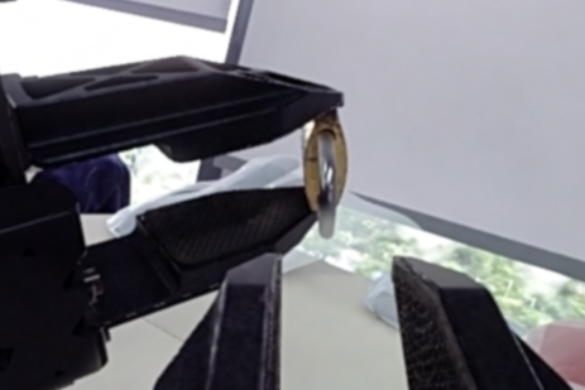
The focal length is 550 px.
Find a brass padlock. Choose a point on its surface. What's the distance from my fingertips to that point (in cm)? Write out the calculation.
Where the fingertips would meet: at (336, 265), depth ≈ 11.0 cm
Brass padlock: at (317, 169), depth ≈ 13.7 cm
Ahead = object depth − fingertip depth = 13.7 − 11.0 = 2.7 cm
Right of the fingertips ≈ -0.2 cm
Down from the fingertips ≈ -2.2 cm
Distance = √(ahead² + right² + down²) = √(2.7² + (-0.2)² + (-2.2)²) = 3.5 cm
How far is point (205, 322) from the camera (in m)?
0.081
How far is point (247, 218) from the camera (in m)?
0.141
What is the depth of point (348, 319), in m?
0.545
